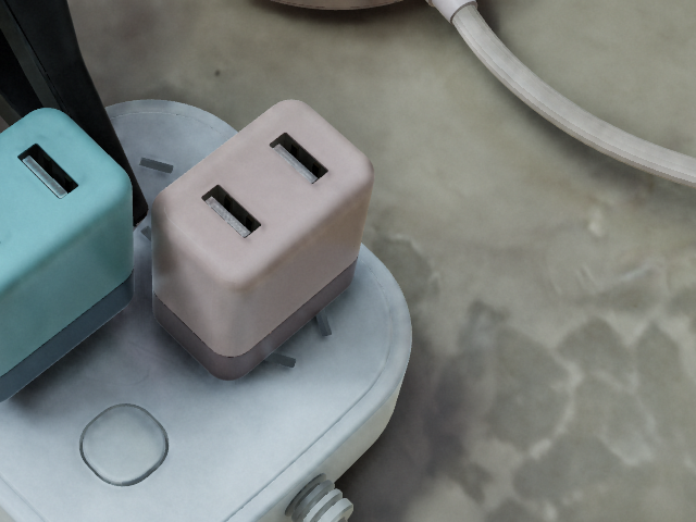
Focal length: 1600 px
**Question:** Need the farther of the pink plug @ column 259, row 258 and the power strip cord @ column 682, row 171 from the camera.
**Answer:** The power strip cord

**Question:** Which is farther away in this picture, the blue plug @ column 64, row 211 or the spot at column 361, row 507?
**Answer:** The spot at column 361, row 507

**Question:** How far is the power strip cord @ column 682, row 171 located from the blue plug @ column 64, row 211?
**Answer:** 16.7 cm

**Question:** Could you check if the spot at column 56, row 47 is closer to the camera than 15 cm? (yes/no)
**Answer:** No

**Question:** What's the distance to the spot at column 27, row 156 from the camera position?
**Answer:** 29.3 cm

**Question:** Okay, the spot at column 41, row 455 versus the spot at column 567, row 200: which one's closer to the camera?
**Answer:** The spot at column 41, row 455

